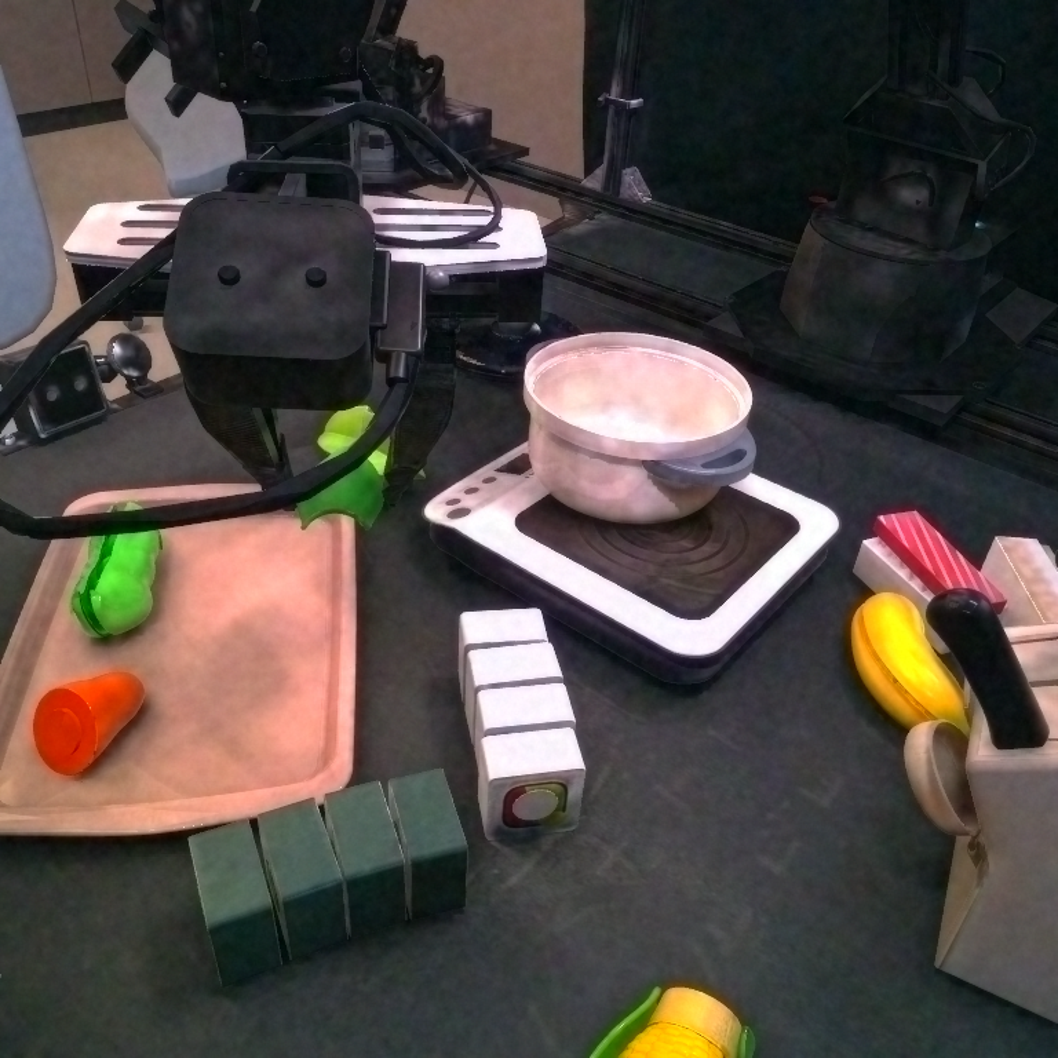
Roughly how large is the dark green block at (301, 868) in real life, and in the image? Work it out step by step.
Actual size: about 5.1 cm
Edge pixels: (284, 805), (324, 948)
Size in pixels = sqrt((324 - 284)^2 + (948 - 805)^2) = 148 px
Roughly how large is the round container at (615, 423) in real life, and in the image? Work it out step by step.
Actual size: about 10.8 cm
Edge pixels: (529, 427), (746, 427)
Size in pixels = 746 - 529 = 217 px
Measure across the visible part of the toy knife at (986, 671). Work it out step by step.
Actual size: about 1.5 cm
Edge pixels: (967, 681), (1016, 656)
Size in pixels = sqrt((1016 - 967)^2 + (681 - 656)^2) = 55 px
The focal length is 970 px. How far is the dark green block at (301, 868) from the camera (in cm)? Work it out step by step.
Distance from the camera = focal length * actual size / size in pixels = 970 * 5.1 / 148 = 33.4 cm
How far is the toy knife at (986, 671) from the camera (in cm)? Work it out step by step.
Distance from the camera = focal length * actual size / size in pixels = 970 * 1.5 / 55 = 26.5 cm
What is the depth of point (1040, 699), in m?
0.30
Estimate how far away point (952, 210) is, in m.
0.64
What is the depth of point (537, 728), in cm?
38.0
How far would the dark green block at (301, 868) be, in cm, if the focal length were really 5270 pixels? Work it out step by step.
Distance from the camera = focal length * actual size / size in pixels = 5270 * 5.1 / 148 = 181.6 cm
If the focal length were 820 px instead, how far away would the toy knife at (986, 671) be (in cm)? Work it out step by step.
Distance from the camera = focal length * actual size / size in pixels = 820 * 1.5 / 55 = 22.4 cm
